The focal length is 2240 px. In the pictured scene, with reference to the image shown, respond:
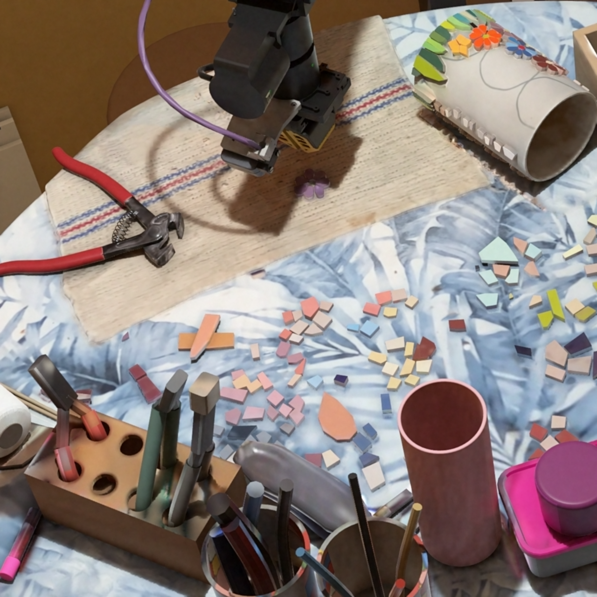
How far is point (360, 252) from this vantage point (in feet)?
7.217

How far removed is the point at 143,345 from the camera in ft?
7.119

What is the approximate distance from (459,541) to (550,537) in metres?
0.079

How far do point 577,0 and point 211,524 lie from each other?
1692mm

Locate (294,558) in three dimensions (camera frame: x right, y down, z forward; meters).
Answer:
(-0.004, 0.230, 1.983)

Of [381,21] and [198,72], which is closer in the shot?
[198,72]

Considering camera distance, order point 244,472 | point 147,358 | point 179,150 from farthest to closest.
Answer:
point 179,150
point 147,358
point 244,472

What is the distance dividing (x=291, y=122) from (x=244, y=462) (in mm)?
352

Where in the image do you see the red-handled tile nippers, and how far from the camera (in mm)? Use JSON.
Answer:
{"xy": [114, 189], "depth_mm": 2272}

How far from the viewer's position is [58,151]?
2320mm

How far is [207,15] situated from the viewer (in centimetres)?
307.9

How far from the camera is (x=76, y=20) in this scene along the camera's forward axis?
9.832 feet

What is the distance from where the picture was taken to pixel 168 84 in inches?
111.80

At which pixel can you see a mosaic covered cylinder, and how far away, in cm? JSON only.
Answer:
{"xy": [494, 71], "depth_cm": 217.6}

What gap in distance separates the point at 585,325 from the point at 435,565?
0.944 ft

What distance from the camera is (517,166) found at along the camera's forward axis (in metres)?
2.176

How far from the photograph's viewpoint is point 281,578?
6.499ft

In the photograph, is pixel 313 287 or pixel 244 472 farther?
pixel 313 287

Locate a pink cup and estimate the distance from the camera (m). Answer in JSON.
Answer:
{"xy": [472, 521], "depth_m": 1.912}

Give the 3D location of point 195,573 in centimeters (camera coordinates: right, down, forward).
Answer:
(-9.2, 24.5, 199.5)
